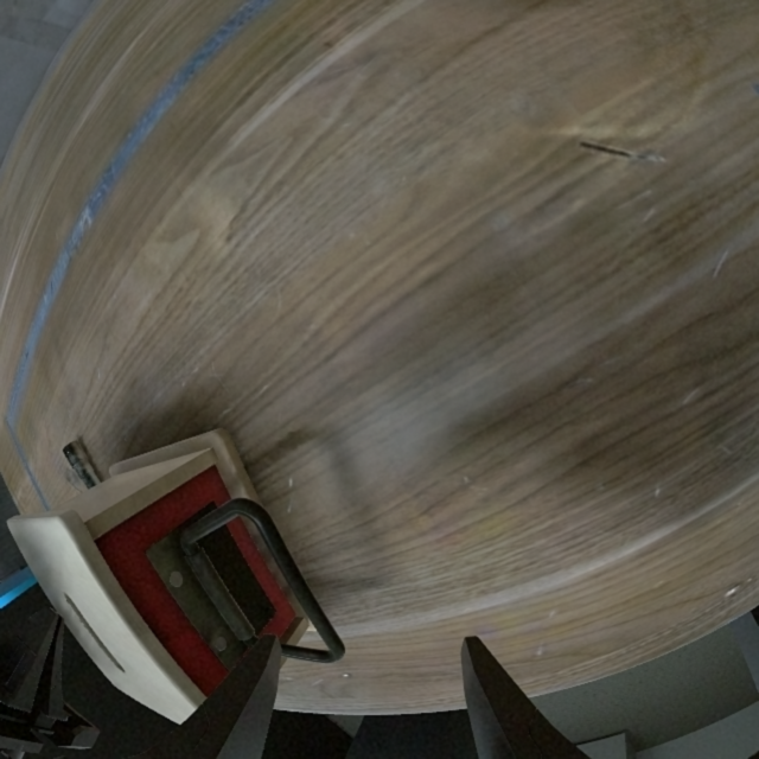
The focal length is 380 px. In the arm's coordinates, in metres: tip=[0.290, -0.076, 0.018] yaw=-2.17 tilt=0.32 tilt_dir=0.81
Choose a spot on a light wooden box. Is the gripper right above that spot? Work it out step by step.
Light wooden box: pixel (118, 645)
Where the gripper would land: (427, 512)
Error right in the image ≈ -0.122 m
Error up in the image ≈ -0.050 m
Image right, in the arm's axes = (cos(yaw), sin(yaw)) = (cos(-2.17), sin(-2.17)) = (-0.564, -0.826)
Image up, in the arm's axes = (-sin(yaw), cos(yaw)) = (0.826, -0.564)
Move = error right × image right + error up × image up = -0.122 × (-0.564, -0.826) + (-0.050) × (0.826, -0.564) = (0.028, 0.129) m
Target = tip + move = (0.290, -0.076) + (0.028, 0.129) = (0.318, 0.053) m
Distance to move = √(0.028² + 0.129²) = 0.132 m
Lined up (within 0.02 m)? 0.132 ≥ 0.02, so no
